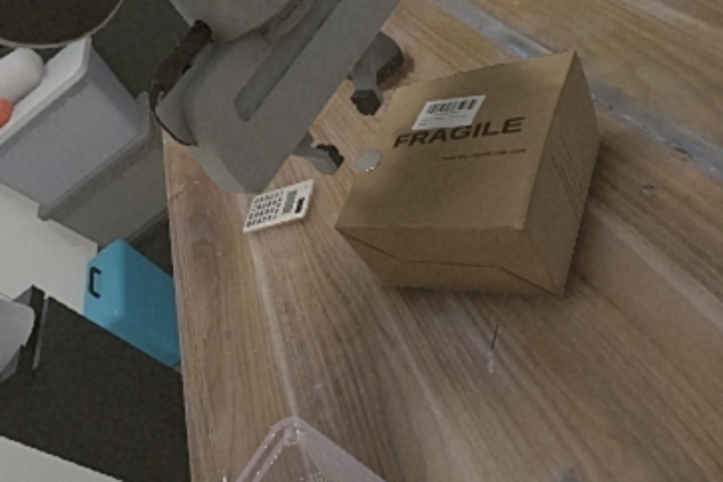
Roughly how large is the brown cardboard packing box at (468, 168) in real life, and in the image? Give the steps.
Actual span ≈ 17.3 cm
Endpoints: (459, 290), (476, 69)
Span in pixels = sqrt((476 - 459)^2 + (290 - 69)^2) = 222 px
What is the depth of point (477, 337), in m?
0.396
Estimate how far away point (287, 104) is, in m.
0.343
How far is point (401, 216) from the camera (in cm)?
38.0
